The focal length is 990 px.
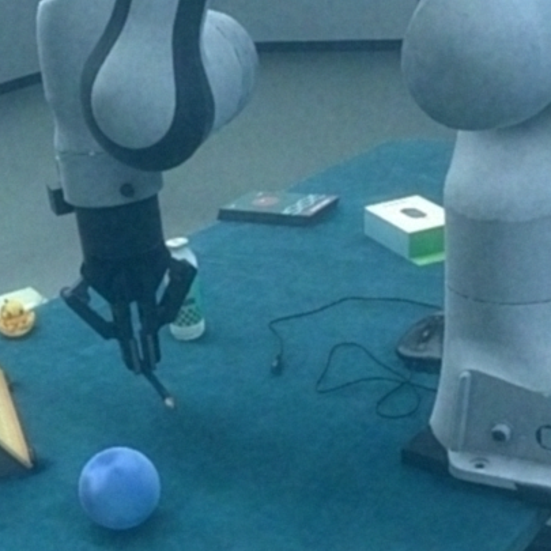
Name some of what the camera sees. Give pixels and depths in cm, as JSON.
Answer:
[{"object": "blue ball", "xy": [135, 487], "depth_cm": 76.4}]

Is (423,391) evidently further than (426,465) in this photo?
Yes

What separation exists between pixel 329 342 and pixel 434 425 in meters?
0.250

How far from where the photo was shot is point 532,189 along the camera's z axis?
0.749 m

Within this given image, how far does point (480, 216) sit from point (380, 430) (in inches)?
9.59

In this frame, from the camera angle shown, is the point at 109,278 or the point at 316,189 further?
the point at 316,189

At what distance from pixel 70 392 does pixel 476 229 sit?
0.483 m

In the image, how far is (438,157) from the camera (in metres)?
1.754

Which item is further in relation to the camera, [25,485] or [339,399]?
[339,399]

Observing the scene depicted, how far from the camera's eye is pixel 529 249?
75.5 centimetres

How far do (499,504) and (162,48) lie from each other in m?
0.432

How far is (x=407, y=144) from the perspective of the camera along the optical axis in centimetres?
185.2

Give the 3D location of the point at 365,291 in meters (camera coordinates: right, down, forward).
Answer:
(0.109, 0.021, 1.220)

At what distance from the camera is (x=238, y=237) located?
1.457 m

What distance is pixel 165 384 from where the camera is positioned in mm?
1034

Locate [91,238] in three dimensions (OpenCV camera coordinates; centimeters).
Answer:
(-16.0, -3.2, 86.1)

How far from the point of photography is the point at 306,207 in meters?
1.497

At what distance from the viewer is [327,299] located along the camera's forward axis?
1207 mm
